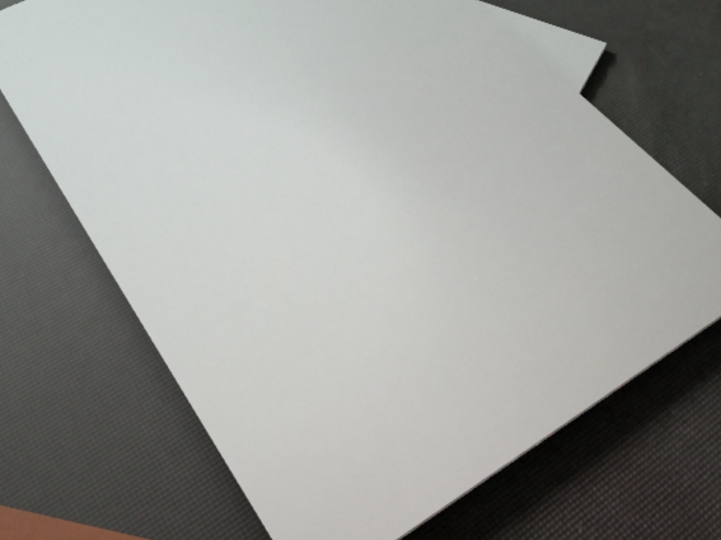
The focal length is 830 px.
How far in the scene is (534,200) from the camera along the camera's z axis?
32.0cm

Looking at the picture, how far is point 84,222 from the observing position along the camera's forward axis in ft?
1.043

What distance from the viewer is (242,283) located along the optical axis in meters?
0.302

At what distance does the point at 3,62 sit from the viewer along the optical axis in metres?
0.366

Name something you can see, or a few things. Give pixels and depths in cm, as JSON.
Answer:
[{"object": "large white board", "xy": [263, 134], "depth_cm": 34.1}]

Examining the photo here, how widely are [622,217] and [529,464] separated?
4.05 inches

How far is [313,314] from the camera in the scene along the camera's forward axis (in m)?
0.294

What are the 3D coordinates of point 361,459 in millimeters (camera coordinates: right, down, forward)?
(0, 61, 265)

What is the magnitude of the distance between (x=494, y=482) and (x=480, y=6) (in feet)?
0.716

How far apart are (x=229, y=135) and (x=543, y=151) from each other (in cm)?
12.7

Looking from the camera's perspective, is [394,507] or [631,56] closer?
[394,507]

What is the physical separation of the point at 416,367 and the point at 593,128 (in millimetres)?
131

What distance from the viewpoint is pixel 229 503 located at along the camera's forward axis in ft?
0.879

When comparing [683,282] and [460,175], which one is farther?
[460,175]

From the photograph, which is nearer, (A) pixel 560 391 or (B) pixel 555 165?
(A) pixel 560 391

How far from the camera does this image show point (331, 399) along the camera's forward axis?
0.277m

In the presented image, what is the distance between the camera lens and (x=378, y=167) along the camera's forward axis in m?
0.330

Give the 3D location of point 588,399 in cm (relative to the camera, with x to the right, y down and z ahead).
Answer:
(7.5, 4.3, 27.5)
